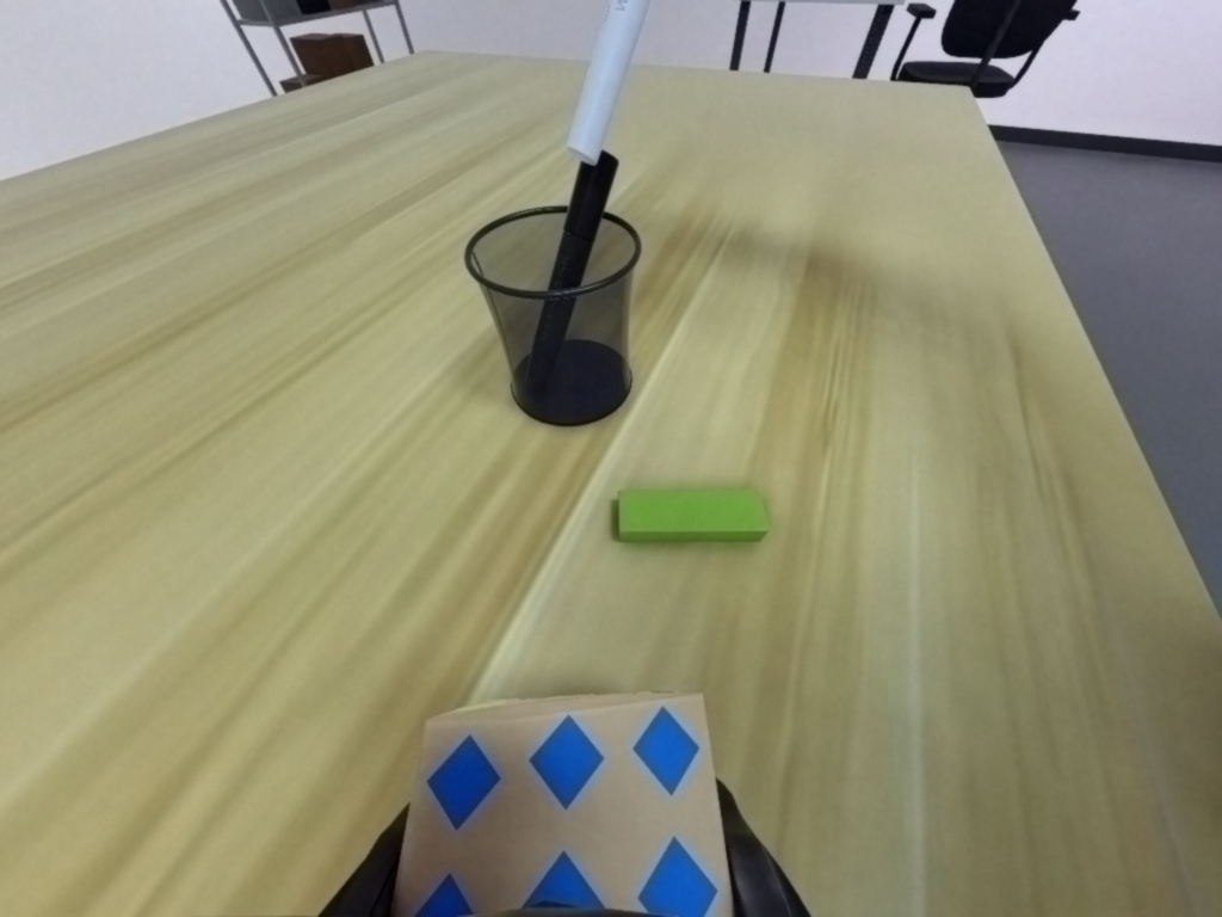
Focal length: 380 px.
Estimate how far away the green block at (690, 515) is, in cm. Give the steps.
Actual span ≈ 7.3 cm
Edge pixels: (618, 515), (766, 515)
Span in the image = 766 − 618 = 148 px
Depth = focal length × actual span / span in the image = 380 × 7.3 / 148 = 18.7 cm
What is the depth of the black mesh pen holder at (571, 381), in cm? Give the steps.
Actual span ≈ 12.3 cm
Edge pixels: (540, 422), (556, 205)
Span in the image = √((556 − 540)² + (422 − 205)²) = 218 px
Depth = focal length × actual span / span in the image = 380 × 12.3 / 218 = 21.4 cm
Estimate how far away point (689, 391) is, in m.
0.26
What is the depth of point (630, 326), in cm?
29.7
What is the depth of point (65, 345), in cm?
29.5
